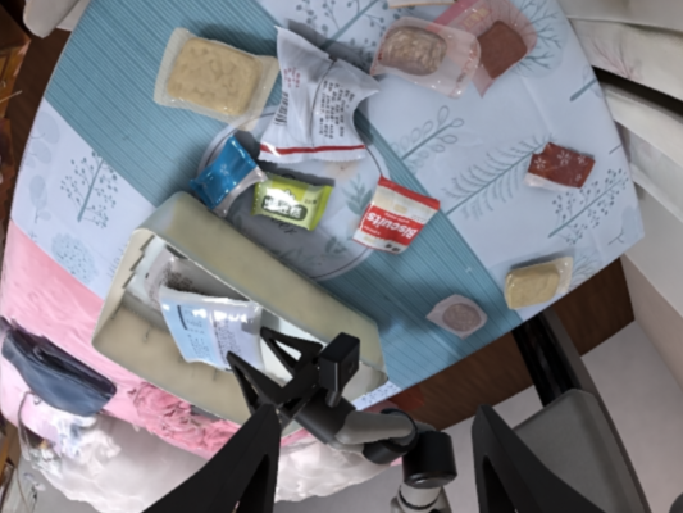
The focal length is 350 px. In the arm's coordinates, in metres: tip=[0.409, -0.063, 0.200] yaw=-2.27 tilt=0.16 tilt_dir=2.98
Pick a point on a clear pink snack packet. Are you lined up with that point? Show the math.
Clear pink snack packet: at (497, 16)
Going straight down, the gripper lands at: (354, 143)
Offset right in the image ≈ 0.128 m
Offset up in the image ≈ 0.122 m
Image right, in the arm's axes = (cos(yaw), sin(yaw)) = (cos(-2.27), sin(-2.27)) = (-0.644, -0.765)
Image up, in the arm's axes = (-sin(yaw), cos(yaw)) = (0.765, -0.644)
Move = offset right × image right + offset up × image up = 0.128 × (-0.644, -0.765) + 0.122 × (0.765, -0.644) = (0.011, -0.176) m
New position = tip + move = (0.409, -0.063) + (0.011, -0.176) = (0.420, -0.239) m
Distance to move = √(0.011² + (-0.176)²) = 0.176 m
Lined up (within 0.02 m)? 0.176 ≥ 0.02, so no
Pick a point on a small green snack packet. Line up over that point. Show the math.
Small green snack packet: at (279, 200)
Going straight down, the gripper lands at: (354, 143)
Offset right in the image ≈ -0.074 m
Offset up in the image ≈ -0.055 m
Image right, in the arm's axes = (cos(yaw), sin(yaw)) = (cos(-2.27), sin(-2.27)) = (-0.644, -0.765)
Image up, in the arm's axes = (-sin(yaw), cos(yaw)) = (0.765, -0.644)
Move = offset right × image right + offset up × image up = -0.074 × (-0.644, -0.765) + (-0.055) × (0.765, -0.644) = (0.006, 0.092) m
New position = tip + move = (0.409, -0.063) + (0.006, 0.092) = (0.415, 0.029) m
Distance to move = √(0.006² + 0.092²) = 0.092 m
Lined up already (within 0.02 m)? 0.092 ≥ 0.02, so no
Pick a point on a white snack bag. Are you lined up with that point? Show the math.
White snack bag: at (312, 100)
Going straight down, the gripper lands at: (354, 143)
Offset right in the image ≈ -0.031 m
Offset up in the image ≈ 0.047 m
Image right, in the arm's axes = (cos(yaw), sin(yaw)) = (cos(-2.27), sin(-2.27)) = (-0.644, -0.765)
Image up, in the arm's axes = (-sin(yaw), cos(yaw)) = (0.765, -0.644)
Move = offset right × image right + offset up × image up = -0.031 × (-0.644, -0.765) + 0.047 × (0.765, -0.644) = (0.056, -0.007) m
New position = tip + move = (0.409, -0.063) + (0.056, -0.007) = (0.465, -0.070) m
Distance to move = √(0.056² + (-0.007)²) = 0.056 m
Lined up (within 0.02 m)? 0.056 ≥ 0.02, so no
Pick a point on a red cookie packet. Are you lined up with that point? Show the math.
Red cookie packet: at (379, 227)
Going straight down, the gripper lands at: (354, 143)
Offset right in the image ≈ 0.025 m
Offset up in the image ≈ -0.099 m
Image right, in the arm's axes = (cos(yaw), sin(yaw)) = (cos(-2.27), sin(-2.27)) = (-0.644, -0.765)
Image up, in the arm's axes = (-sin(yaw), cos(yaw)) = (0.765, -0.644)
Move = offset right × image right + offset up × image up = 0.025 × (-0.644, -0.765) + (-0.099) × (0.765, -0.644) = (-0.092, 0.045) m
New position = tip + move = (0.409, -0.063) + (-0.092, 0.045) = (0.317, -0.018) m
Distance to move = √((-0.092)² + 0.045²) = 0.102 m
Lined up (within 0.02 m)? 0.102 ≥ 0.02, so no
